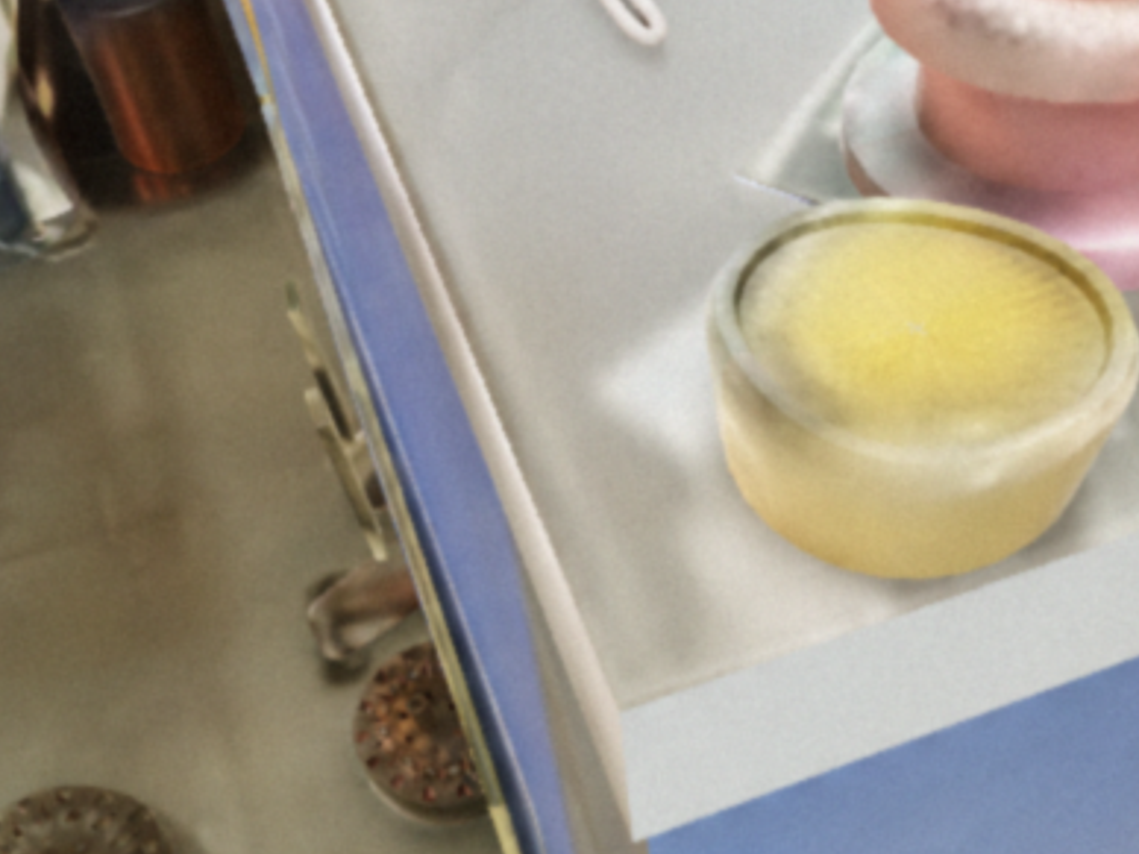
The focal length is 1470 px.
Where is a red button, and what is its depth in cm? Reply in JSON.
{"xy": [1067, 112], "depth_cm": 13.0}
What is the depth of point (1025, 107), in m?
0.131
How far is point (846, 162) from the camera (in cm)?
14.6
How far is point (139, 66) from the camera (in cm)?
127.3
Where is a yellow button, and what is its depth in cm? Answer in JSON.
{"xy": [852, 432], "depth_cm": 10.8}
